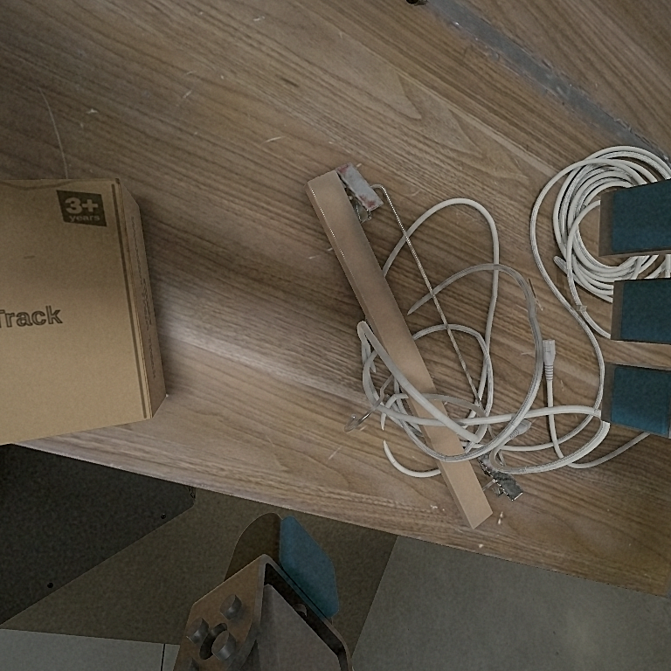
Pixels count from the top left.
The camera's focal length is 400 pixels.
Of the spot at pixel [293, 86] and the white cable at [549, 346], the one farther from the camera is the white cable at [549, 346].
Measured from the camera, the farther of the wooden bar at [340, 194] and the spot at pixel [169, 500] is the spot at pixel [169, 500].
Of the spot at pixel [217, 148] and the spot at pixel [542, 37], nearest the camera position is the spot at pixel [217, 148].
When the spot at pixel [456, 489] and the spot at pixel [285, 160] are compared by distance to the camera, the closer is the spot at pixel [285, 160].
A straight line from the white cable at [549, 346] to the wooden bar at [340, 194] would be 0.26 m long.
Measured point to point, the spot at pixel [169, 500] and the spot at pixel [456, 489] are 0.64 m apart.
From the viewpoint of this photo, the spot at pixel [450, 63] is 0.36 m away.
